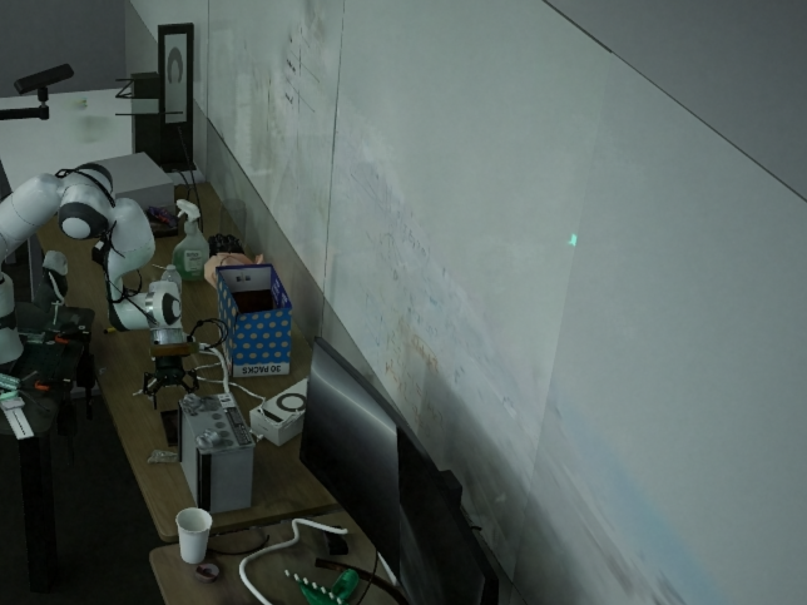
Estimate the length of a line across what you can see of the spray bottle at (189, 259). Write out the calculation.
Actual size: about 19.8 cm
Opposite edges: (186, 280), (197, 221)
Size in pixels = sqrt((197 - 186)^2 + (280 - 221)^2) = 60 px
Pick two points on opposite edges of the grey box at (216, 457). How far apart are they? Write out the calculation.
Actual size: about 30.3 cm
Opposite edges: (216, 394), (216, 513)
Size in pixels = 513 - 394 = 119 px
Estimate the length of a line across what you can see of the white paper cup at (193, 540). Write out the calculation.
Actual size: about 13.4 cm
Opposite edges: (193, 507), (193, 563)
Size in pixels = 563 - 507 = 56 px
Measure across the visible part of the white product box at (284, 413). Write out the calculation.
Actual size: about 13.0 cm
Opposite edges: (274, 395), (297, 434)
Size in pixels = sqrt((297 - 274)^2 + (434 - 395)^2) = 45 px
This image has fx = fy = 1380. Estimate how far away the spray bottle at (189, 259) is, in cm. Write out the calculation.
Depth = focal length * actual size / size in pixels = 1380 * 19.8 / 60 = 455.4 cm
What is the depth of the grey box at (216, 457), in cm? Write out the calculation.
Depth = focal length * actual size / size in pixels = 1380 * 30.3 / 119 = 351.4 cm
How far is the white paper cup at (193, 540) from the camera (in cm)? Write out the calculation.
Depth = focal length * actual size / size in pixels = 1380 * 13.4 / 56 = 330.2 cm
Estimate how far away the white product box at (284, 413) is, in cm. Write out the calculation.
Depth = focal length * actual size / size in pixels = 1380 * 13.0 / 45 = 398.7 cm
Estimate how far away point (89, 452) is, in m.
4.778
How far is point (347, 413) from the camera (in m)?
3.120
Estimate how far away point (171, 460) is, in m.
3.631
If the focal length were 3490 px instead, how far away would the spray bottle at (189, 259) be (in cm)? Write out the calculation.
Depth = focal length * actual size / size in pixels = 3490 * 19.8 / 60 = 1151.7 cm
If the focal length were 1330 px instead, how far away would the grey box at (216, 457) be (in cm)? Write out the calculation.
Depth = focal length * actual size / size in pixels = 1330 * 30.3 / 119 = 338.6 cm
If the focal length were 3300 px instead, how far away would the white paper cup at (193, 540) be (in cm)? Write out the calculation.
Depth = focal length * actual size / size in pixels = 3300 * 13.4 / 56 = 789.6 cm
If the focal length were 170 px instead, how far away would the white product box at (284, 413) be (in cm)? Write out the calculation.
Depth = focal length * actual size / size in pixels = 170 * 13.0 / 45 = 49.1 cm
